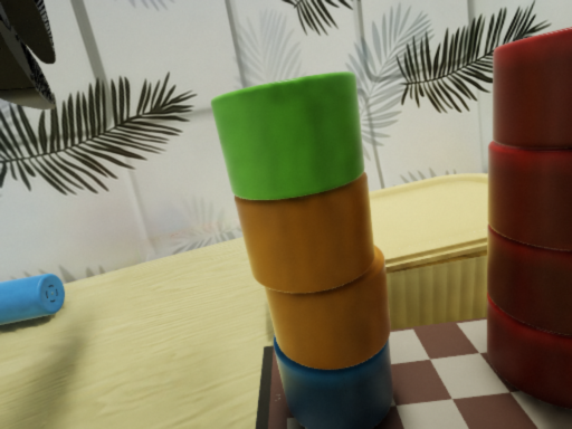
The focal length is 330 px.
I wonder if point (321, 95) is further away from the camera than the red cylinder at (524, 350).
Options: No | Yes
No

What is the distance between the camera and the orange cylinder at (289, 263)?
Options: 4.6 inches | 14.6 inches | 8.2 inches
4.6 inches

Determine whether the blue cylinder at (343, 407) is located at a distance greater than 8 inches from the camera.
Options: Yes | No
No

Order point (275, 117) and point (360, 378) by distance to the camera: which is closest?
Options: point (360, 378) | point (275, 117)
point (275, 117)

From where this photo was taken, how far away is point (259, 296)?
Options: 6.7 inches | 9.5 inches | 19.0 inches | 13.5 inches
13.5 inches

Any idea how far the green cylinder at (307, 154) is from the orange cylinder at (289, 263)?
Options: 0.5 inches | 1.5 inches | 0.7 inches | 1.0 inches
1.5 inches

